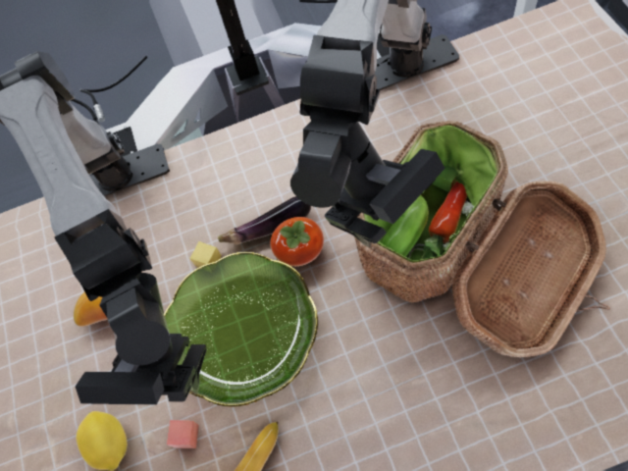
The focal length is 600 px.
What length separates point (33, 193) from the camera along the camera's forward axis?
207.4 cm

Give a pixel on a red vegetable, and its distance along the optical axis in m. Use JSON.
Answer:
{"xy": [443, 220], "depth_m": 0.952}

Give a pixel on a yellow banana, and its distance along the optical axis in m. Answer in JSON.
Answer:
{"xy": [254, 462], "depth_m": 0.836}

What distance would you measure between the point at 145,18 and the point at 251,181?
5.331ft

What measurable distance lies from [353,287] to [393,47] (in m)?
0.44

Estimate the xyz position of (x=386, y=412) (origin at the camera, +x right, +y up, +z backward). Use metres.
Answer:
(0.106, -0.261, -0.877)

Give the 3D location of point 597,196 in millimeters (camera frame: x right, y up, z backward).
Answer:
(468, 64, -987)

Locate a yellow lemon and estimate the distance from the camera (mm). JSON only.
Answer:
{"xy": [93, 446], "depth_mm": 845}

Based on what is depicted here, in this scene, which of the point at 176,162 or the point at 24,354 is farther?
the point at 176,162

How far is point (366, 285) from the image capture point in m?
0.97

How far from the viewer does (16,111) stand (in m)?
0.67

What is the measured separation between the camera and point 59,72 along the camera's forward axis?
30.01 inches

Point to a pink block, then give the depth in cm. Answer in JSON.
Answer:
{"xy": [187, 439], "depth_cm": 86.1}

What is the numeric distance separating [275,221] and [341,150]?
0.37 m

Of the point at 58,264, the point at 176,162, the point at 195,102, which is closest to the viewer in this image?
the point at 58,264

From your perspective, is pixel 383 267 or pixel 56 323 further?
pixel 56 323

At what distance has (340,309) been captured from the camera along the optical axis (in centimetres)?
95.7

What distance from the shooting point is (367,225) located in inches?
28.66

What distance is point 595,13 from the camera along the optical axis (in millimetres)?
1164

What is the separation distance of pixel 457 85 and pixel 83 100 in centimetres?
160.9

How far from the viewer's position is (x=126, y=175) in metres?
1.10
